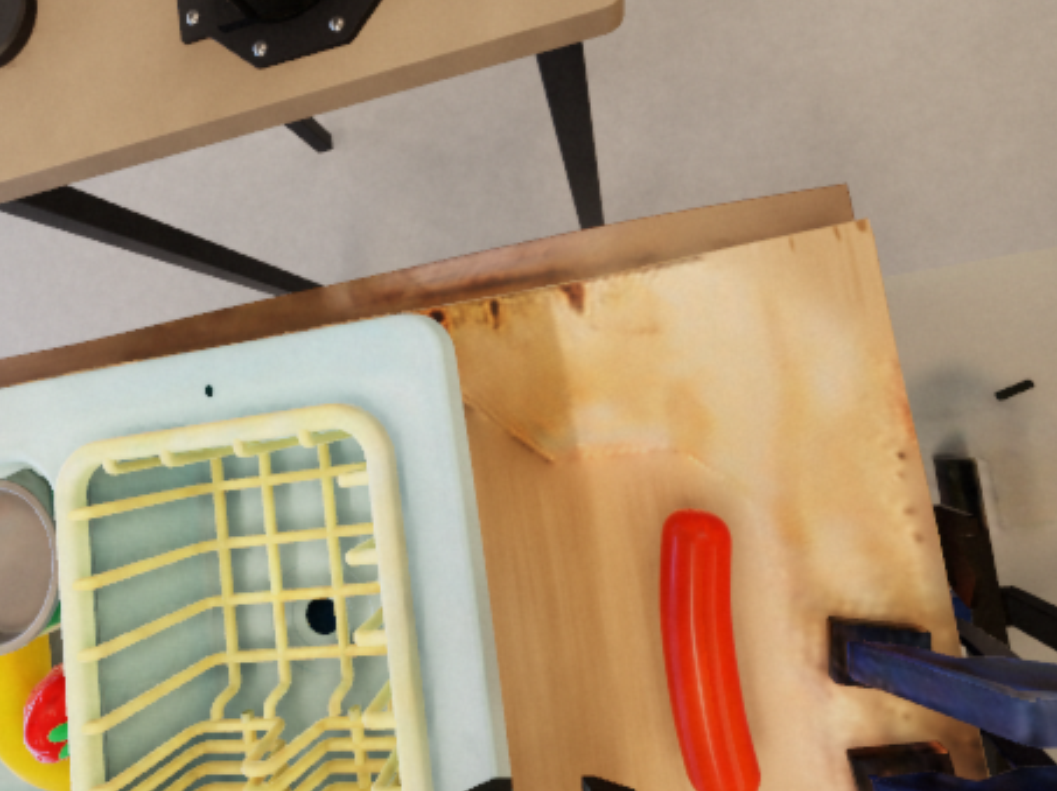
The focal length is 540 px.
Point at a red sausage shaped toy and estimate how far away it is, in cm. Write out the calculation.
Pixel: (708, 701)
Edge pixels: (665, 663), (736, 655)
Apparent span = sqrt((736 - 665)^2 + (663 - 655)^2) = 71 px
Real span: about 2.8 cm
Depth = focal length * real span / apparent span = 540 * 2.8 / 71 = 21.3 cm
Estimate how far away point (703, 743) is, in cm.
20.5
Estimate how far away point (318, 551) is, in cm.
24.0
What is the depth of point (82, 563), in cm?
19.7
